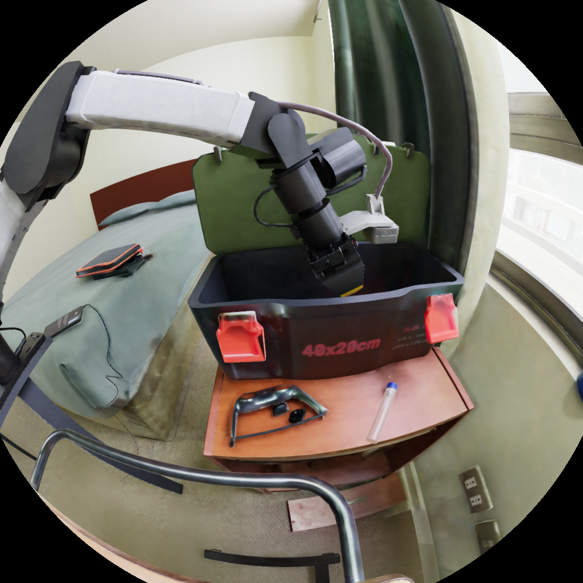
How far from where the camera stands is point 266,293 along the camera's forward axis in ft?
1.422

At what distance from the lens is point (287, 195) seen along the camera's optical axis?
0.788ft

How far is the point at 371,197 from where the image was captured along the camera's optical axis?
0.919 ft

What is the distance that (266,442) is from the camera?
0.254 m

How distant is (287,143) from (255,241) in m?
0.213

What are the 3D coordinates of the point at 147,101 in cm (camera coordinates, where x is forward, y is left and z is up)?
(11.7, 12.7, 16.8)

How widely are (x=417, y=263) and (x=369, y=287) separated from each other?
0.362ft

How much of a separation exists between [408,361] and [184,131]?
0.457 metres

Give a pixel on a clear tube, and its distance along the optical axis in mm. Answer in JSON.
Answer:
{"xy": [375, 426], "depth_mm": 247}

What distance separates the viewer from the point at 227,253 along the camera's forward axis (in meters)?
0.387

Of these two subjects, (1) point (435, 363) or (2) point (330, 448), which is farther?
(1) point (435, 363)

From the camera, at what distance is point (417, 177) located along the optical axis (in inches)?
12.81

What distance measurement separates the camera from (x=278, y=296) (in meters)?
0.441

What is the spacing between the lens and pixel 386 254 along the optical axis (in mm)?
402

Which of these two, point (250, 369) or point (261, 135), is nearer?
point (261, 135)

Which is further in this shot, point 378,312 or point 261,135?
point 378,312

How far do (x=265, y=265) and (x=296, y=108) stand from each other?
0.898 ft

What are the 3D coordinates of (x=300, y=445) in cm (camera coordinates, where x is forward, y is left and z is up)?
(24.8, -1.2, -20.3)
